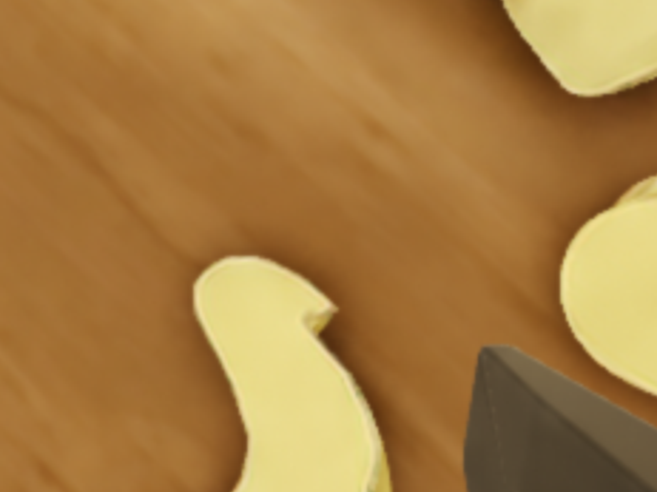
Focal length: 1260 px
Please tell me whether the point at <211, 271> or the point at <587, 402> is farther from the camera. point at <211, 271>
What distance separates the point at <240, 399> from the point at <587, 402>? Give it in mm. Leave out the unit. 174
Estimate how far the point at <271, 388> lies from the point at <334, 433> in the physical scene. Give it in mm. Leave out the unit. 16
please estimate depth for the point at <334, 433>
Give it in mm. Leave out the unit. 262
